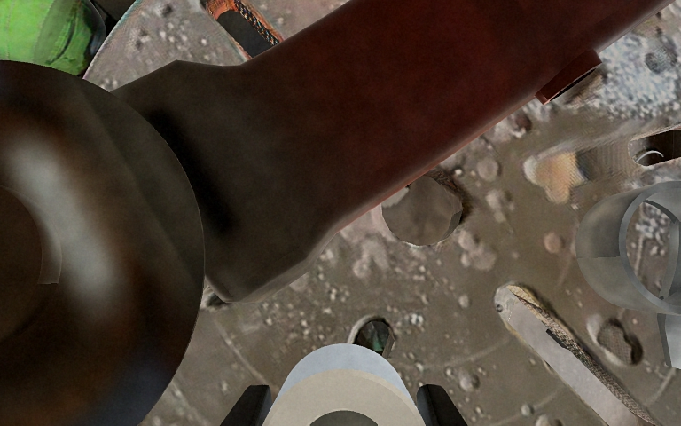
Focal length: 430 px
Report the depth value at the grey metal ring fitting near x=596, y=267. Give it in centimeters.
About 13.6 centimeters.
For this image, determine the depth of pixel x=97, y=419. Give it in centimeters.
About 7.5 centimeters.
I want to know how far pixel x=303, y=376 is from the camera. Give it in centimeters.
About 8.7 centimeters.
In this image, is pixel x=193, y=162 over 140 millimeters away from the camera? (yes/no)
No.
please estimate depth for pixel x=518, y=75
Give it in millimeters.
About 111 millimeters.
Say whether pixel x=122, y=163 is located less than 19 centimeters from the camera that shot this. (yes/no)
Yes.
